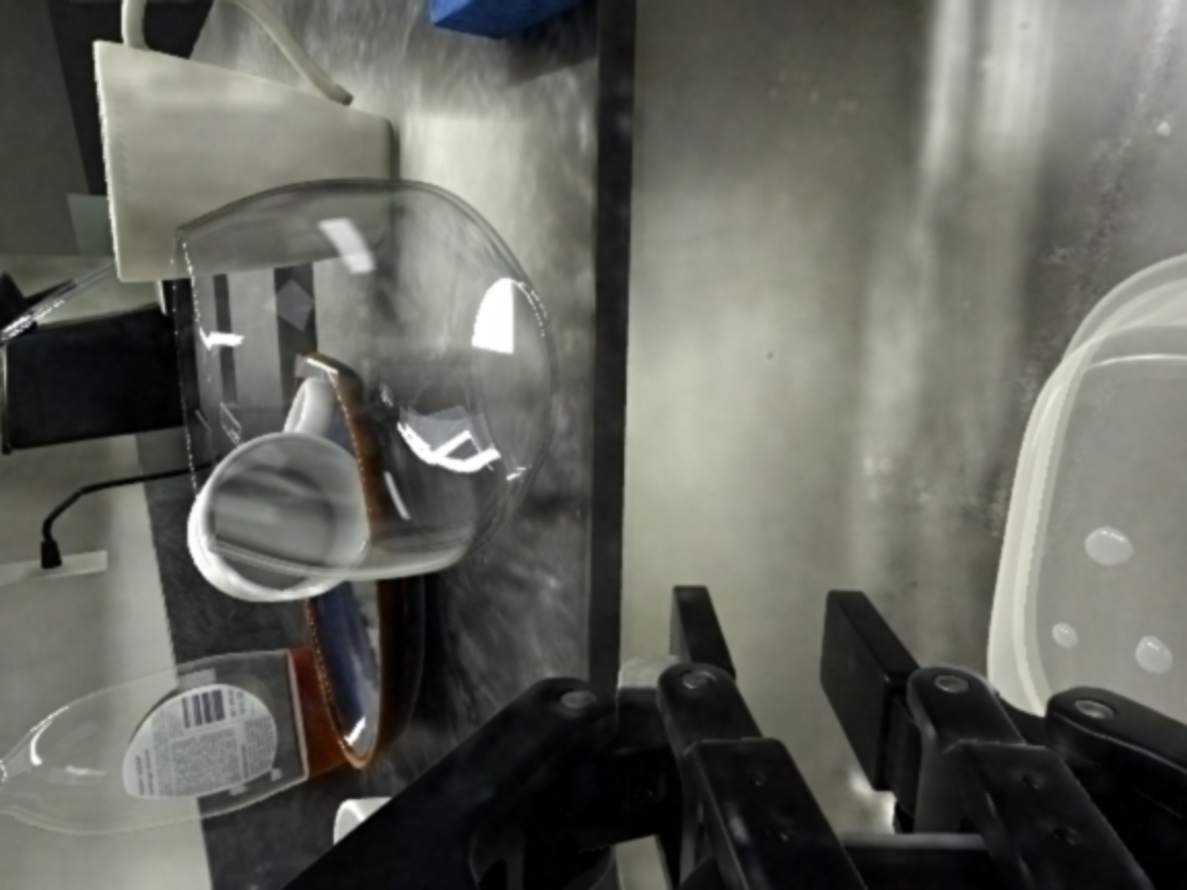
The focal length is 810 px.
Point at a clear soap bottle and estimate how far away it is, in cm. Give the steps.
Location: (235, 720)
Edge pixels: (137, 678), (179, 823)
Apparent span = √((179 - 137)² + (823 - 678)²) = 151 px
Actual span ≈ 9.2 cm
Distance = focal length × actual span / apparent span = 810 × 9.2 / 151 = 49.4 cm
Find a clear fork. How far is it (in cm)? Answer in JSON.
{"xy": [52, 299], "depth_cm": 33.5}
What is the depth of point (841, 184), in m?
0.265
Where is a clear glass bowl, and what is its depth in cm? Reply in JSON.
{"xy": [431, 382], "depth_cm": 19.9}
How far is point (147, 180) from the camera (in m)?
0.301
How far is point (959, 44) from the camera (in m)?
0.265
